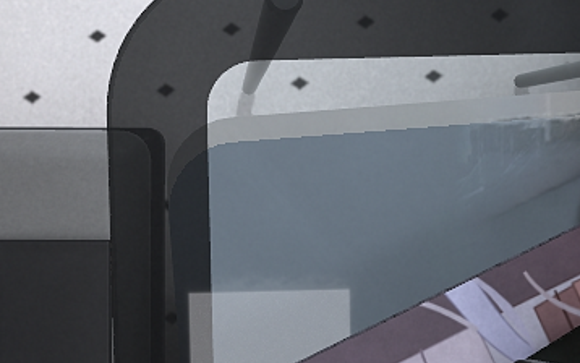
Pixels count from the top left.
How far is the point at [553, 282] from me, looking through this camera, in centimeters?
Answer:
Estimated at 27.8 cm.
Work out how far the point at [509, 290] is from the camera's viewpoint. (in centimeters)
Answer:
It's about 27.4 cm away.
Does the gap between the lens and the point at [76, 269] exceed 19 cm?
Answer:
yes
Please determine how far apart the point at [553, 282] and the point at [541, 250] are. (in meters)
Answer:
I get 0.021 m.
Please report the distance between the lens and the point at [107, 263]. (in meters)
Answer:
That's 0.456 m.
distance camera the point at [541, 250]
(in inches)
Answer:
10.8 in.
